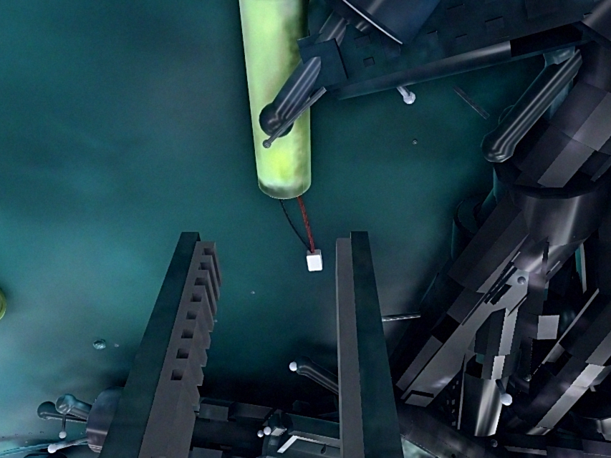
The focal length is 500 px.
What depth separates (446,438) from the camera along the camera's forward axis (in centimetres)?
18.2

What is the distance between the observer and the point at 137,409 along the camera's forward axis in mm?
76

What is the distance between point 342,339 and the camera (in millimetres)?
85

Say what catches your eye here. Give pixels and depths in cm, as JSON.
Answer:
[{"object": "dark mechanism", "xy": [480, 400], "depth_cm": 17.0}]

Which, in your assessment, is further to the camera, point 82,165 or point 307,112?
point 82,165

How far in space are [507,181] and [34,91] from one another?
0.394 ft

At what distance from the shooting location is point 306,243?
16.4cm

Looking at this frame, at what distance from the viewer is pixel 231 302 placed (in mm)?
185

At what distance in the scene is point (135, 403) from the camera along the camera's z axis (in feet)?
0.253

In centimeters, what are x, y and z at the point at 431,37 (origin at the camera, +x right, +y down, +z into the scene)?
(2.4, -3.6, 9.3)

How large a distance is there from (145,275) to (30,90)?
7.1 centimetres

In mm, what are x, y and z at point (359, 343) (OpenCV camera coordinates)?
(9, 19, 84)

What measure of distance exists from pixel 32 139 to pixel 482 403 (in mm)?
164

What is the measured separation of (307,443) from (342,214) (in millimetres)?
100

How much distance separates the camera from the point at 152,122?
13.4cm

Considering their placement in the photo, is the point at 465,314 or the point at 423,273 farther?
the point at 423,273

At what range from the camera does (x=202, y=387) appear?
0.226 metres

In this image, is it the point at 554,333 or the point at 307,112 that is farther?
the point at 554,333
